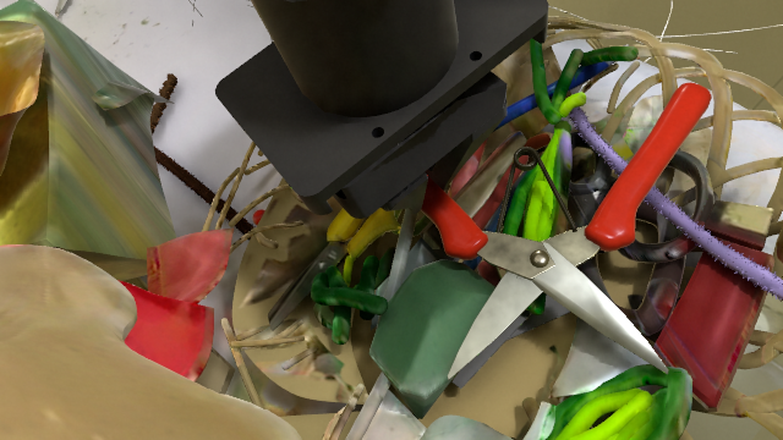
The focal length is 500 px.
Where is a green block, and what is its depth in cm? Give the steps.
Pixel: (422, 345)
Opposite edges: (397, 392), (455, 261)
Apparent size = sqrt((455 - 397)**2 + (392 - 261)**2) = 143 px
True size ~ 6.9 cm
Distance = focal length * true size / apparent size = 500 * 6.9 / 143 = 24.1 cm
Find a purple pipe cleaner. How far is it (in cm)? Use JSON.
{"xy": [735, 259], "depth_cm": 21.1}
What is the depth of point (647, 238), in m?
0.264
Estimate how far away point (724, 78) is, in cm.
24.1
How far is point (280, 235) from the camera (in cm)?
27.3
